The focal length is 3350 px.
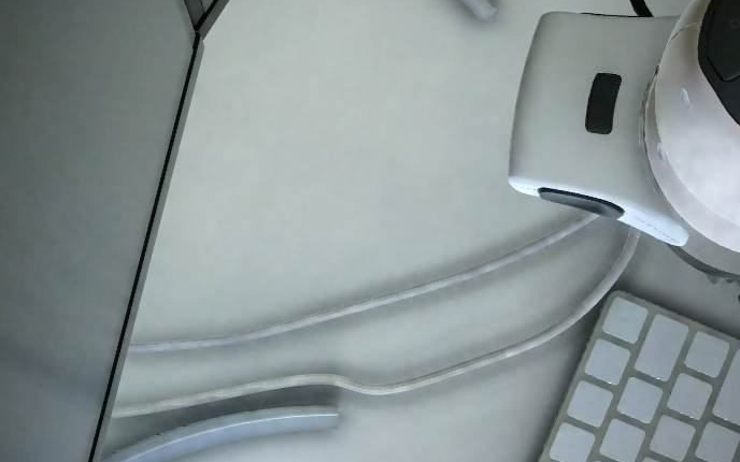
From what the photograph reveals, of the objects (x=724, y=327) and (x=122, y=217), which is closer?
(x=122, y=217)

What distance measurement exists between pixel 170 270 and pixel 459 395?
132 millimetres

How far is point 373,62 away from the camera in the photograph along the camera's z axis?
141.7 cm

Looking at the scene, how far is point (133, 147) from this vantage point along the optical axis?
44.12 inches

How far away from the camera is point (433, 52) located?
4.652 feet

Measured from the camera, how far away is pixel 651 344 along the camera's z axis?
138.2 centimetres

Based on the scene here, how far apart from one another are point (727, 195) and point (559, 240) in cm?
34.7

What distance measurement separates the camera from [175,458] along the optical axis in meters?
1.383

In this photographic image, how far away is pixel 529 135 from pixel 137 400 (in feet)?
0.960

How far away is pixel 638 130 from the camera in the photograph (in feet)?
3.768

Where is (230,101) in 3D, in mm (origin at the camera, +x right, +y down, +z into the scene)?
(-59, -55, 1413)

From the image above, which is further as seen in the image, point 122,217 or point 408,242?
point 408,242

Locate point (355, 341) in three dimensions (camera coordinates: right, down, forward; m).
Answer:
(-0.006, 0.046, 1.393)

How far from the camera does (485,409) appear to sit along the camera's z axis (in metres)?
1.388

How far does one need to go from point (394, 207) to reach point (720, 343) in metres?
0.147

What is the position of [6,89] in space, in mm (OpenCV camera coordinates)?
(-97, -38, 896)

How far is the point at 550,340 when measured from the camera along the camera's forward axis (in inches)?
54.88

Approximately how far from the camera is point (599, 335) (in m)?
1.383

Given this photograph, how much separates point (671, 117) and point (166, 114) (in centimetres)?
20.4

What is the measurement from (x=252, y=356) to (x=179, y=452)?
51mm
